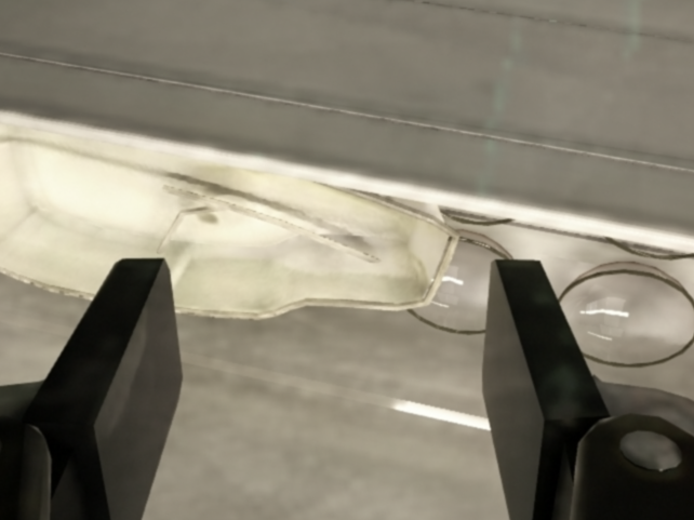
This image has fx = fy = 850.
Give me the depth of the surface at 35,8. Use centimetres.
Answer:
around 20.3 centimetres
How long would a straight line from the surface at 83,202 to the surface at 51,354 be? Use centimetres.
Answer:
around 9.5 centimetres
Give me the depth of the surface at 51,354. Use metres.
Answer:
around 0.347 metres
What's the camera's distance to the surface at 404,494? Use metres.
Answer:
around 0.303 metres
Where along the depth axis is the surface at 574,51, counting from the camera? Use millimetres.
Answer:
around 191 millimetres
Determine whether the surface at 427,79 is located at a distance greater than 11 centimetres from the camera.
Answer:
yes
